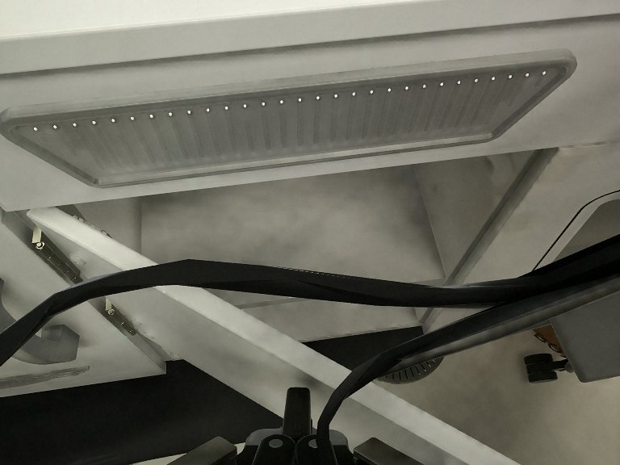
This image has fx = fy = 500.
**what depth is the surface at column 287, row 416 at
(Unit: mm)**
180 millimetres.

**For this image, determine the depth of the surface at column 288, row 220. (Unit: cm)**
40.7 centimetres.

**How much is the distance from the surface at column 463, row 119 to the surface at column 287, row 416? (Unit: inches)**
5.1 inches.

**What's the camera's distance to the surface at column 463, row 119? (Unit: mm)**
193 millimetres.

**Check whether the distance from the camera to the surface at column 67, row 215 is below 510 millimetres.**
Yes.

